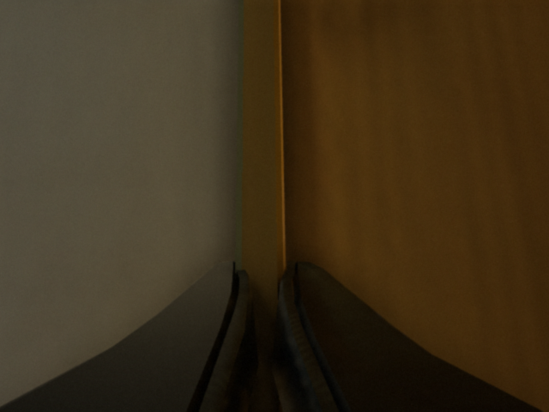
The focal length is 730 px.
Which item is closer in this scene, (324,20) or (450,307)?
(450,307)

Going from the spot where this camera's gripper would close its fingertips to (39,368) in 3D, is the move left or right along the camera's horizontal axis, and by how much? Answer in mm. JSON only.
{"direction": "left", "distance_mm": 30}

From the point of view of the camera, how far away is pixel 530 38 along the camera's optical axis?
11.3 centimetres

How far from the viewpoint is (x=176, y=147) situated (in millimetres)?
113

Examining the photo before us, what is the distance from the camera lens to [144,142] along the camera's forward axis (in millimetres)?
113

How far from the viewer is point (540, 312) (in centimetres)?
9.3

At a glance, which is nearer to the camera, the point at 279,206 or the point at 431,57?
the point at 279,206

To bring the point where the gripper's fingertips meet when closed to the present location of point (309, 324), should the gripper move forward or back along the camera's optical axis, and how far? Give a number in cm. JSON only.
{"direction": "back", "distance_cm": 2.7}

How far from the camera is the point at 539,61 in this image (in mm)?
111

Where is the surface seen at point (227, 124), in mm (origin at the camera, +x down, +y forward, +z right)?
(-13, 115, -7)

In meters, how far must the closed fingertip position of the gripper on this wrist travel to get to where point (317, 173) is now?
0.024

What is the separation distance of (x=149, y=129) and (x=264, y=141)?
3.3 centimetres

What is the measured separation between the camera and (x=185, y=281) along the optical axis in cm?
10.4

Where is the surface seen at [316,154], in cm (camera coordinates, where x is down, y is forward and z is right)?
(-0.7, 10.3, 0.6)

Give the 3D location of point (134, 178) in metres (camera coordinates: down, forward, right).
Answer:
(-0.004, 0.110, -0.021)

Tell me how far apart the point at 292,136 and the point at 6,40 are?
0.052m

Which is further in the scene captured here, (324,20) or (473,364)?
(324,20)

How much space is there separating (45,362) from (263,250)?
38 mm

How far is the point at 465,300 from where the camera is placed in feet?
0.307

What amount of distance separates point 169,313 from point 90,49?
7.2cm

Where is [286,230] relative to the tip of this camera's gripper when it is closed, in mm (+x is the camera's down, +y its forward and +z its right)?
(-9, 11, 3)

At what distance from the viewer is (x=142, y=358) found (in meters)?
0.049

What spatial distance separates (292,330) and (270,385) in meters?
0.019

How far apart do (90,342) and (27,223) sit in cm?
2.1

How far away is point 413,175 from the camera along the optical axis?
4.00 inches
